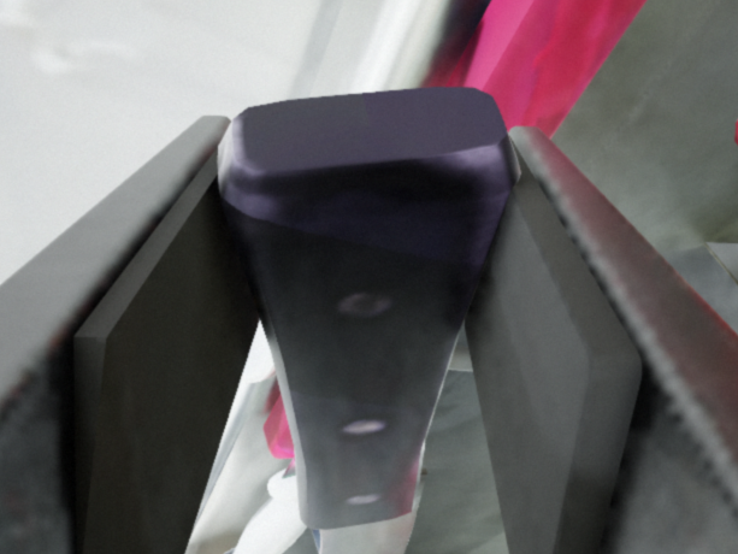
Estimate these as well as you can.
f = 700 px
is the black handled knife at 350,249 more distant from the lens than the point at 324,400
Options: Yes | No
No
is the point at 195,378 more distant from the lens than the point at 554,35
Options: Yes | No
No
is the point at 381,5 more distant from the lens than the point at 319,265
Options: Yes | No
Yes
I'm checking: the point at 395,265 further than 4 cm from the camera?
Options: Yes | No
Yes
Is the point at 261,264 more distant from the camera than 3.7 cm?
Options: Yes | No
Yes
